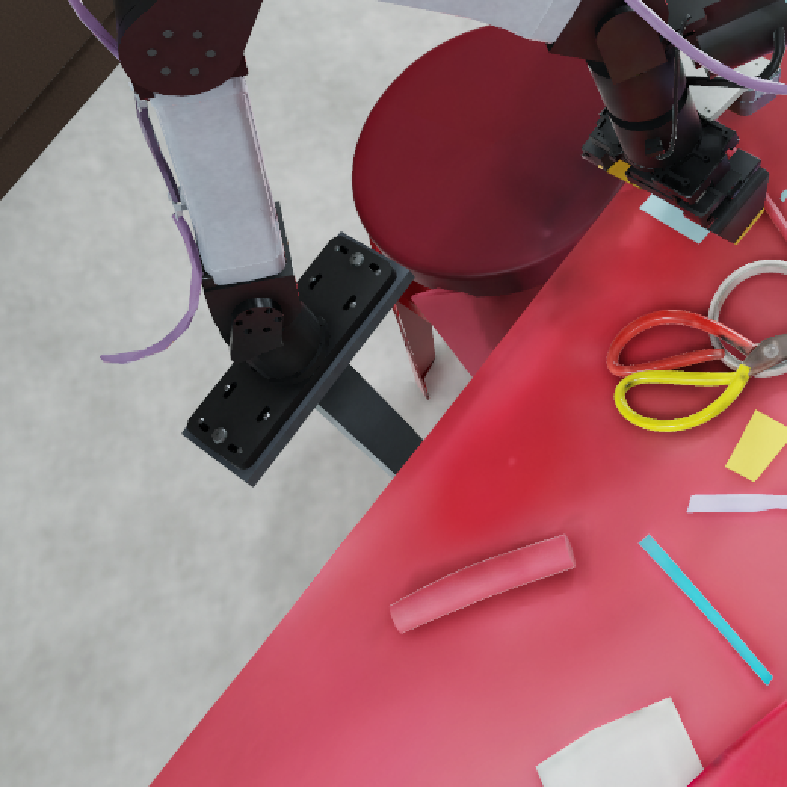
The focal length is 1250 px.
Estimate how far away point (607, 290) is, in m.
0.95
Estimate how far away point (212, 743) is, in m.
0.89
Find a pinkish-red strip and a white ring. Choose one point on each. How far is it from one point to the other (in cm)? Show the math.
Pinkish-red strip: pixel (499, 577), depth: about 86.0 cm
White ring: pixel (745, 272), depth: about 91.5 cm
Difference across the image: about 28.0 cm
Depth difference = 91.5 - 86.0 = 5.5 cm
Distance = sqrt(difference across the image^2 + depth difference^2) = sqrt(28.0^2 + 5.5^2) = 28.5 cm
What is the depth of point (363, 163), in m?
1.40
